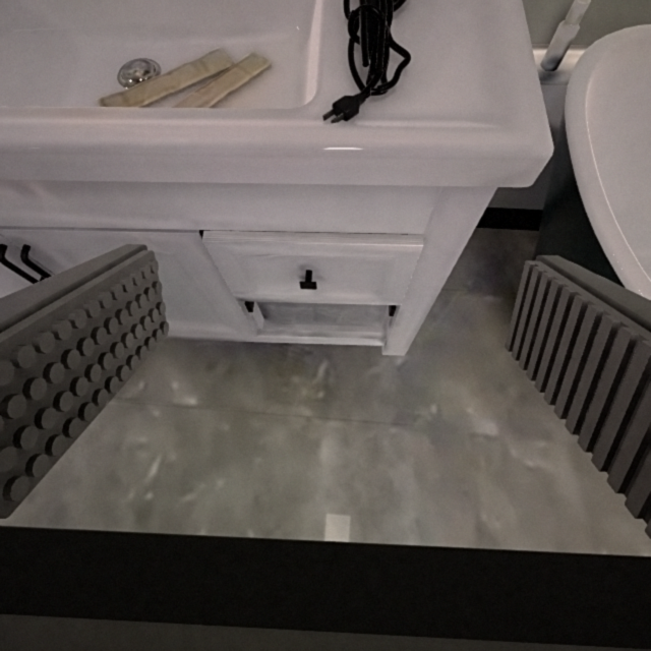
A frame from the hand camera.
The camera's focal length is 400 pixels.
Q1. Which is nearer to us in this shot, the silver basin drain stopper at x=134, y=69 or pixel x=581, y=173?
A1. Pixel x=581, y=173

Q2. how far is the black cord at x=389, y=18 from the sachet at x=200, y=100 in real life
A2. 30.5 centimeters

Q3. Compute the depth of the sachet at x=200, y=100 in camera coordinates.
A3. 57.8 centimeters

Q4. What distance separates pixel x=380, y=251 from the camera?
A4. 54.1 centimeters

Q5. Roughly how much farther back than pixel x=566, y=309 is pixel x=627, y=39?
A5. 50.3 centimeters

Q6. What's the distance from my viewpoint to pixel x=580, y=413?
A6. 6.6 centimeters

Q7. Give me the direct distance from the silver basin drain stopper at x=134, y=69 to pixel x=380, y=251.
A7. 47.3 centimeters

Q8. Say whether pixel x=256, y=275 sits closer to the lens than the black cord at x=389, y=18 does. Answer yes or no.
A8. No

